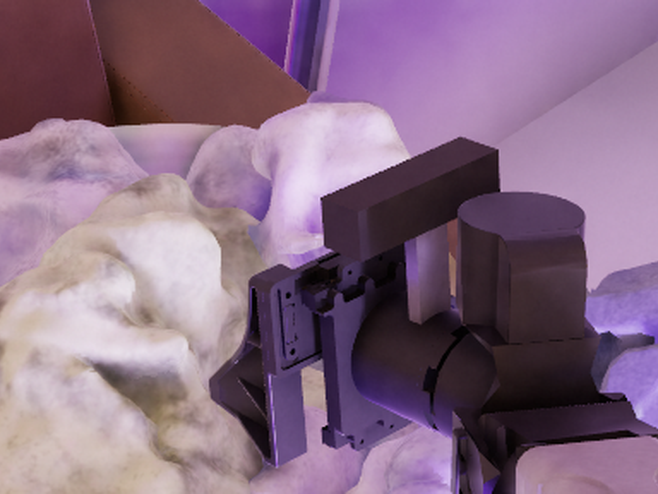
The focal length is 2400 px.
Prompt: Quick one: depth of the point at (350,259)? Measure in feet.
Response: 3.7 ft

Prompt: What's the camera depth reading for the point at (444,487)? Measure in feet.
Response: 4.1 ft

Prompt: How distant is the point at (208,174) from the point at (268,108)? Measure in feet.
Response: 0.6 ft

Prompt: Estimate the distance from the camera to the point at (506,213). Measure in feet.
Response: 3.5 ft

